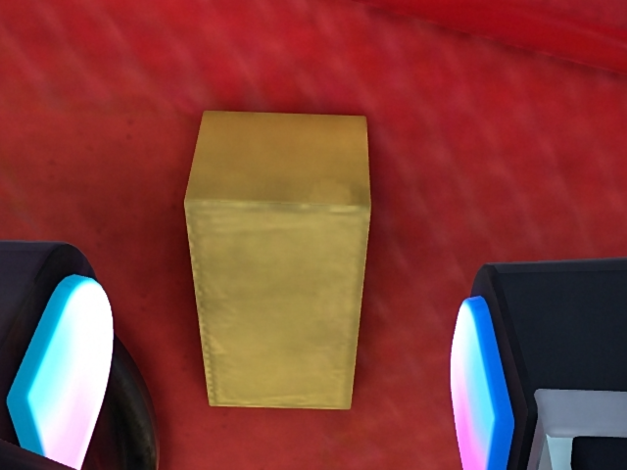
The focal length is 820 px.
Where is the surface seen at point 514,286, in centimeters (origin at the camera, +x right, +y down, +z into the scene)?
(2.1, 0.5, 8.6)

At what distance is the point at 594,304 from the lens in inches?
3.28

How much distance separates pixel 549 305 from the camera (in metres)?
0.083

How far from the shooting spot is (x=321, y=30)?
14.3cm

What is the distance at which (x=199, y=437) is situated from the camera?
17.5 cm

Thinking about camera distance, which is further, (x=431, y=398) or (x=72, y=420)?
(x=431, y=398)

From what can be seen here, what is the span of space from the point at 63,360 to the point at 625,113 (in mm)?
110

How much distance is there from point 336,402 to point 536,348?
0.096m

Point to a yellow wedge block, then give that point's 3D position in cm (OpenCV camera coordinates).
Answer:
[287,272], at (-0.4, 0.6, 14.0)

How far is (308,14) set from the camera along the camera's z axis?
0.142 metres

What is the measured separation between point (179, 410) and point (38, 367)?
9.5 cm

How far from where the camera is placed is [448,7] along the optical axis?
0.136 metres

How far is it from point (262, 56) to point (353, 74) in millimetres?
17

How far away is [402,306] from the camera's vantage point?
0.163 metres

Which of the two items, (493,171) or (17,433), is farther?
(493,171)

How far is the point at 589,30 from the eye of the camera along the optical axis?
133 mm

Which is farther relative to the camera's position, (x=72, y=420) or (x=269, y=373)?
(x=269, y=373)

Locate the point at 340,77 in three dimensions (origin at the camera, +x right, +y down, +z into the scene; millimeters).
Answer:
(5, -28, 146)
